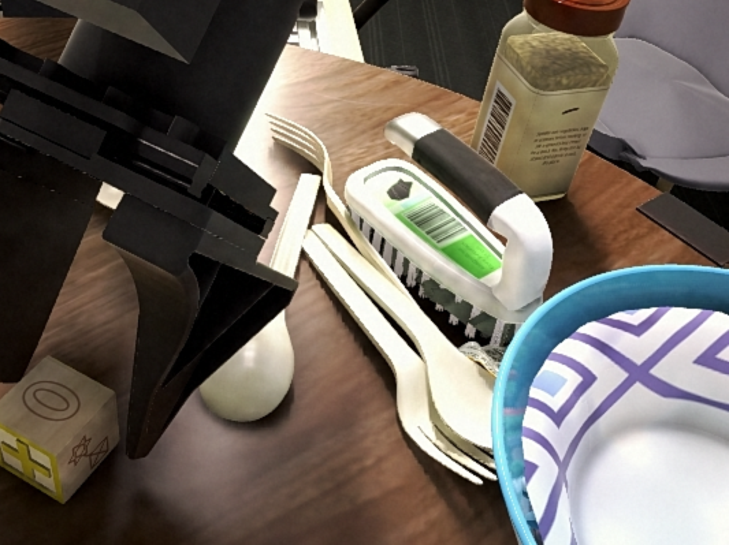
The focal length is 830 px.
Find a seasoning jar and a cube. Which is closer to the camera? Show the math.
Seasoning jar: pixel (528, 97), depth ≈ 37.3 cm
Cube: pixel (58, 426), depth ≈ 26.5 cm
Depths: 26.5 < 37.3
Closer: cube
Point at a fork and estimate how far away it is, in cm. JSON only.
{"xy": [350, 228], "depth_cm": 37.5}
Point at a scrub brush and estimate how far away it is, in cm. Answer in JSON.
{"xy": [405, 205], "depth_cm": 36.7}
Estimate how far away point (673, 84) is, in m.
1.93
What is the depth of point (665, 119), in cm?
183.7
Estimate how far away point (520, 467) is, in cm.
26.1
